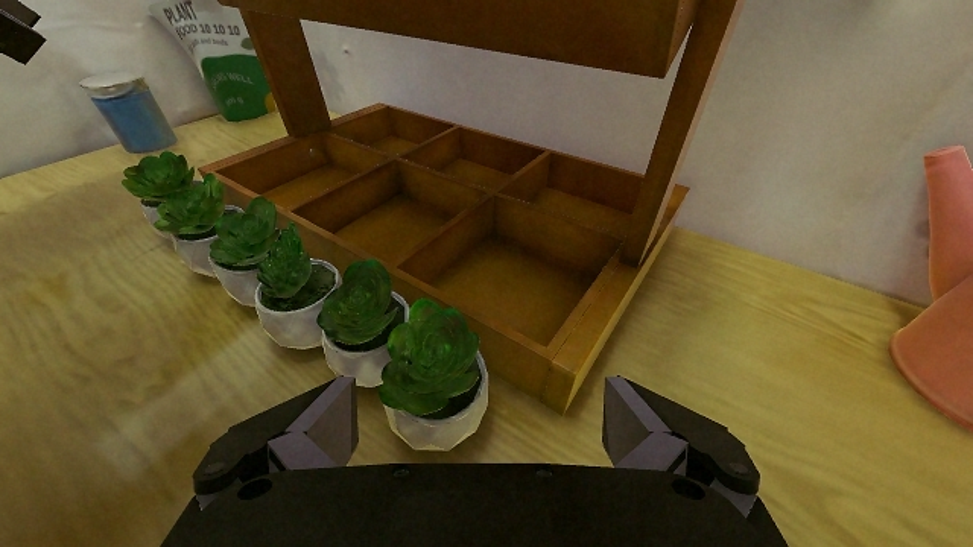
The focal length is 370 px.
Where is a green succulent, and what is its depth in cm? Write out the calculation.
Position in the image: (432, 385)
Edge pixels: (433, 300), (433, 449)
Span in the image = 449 - 300 = 149 px
Real span ≈ 8.1 cm
Depth = focal length * real span / span in the image = 370 * 8.1 / 149 = 20.1 cm
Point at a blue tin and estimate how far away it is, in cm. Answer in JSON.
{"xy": [151, 129], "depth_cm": 51.2}
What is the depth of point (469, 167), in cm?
48.1
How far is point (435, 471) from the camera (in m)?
0.062
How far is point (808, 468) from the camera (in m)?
0.217
